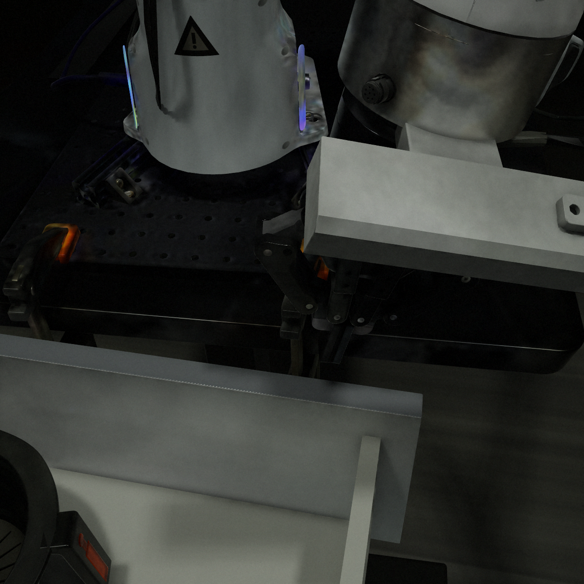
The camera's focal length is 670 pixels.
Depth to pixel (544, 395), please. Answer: about 138.0 cm
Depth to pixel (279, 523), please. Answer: about 52.0 cm
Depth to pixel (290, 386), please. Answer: about 43.5 cm
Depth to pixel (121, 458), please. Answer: about 52.7 cm
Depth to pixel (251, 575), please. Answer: about 49.1 cm
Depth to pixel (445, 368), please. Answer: about 144.2 cm
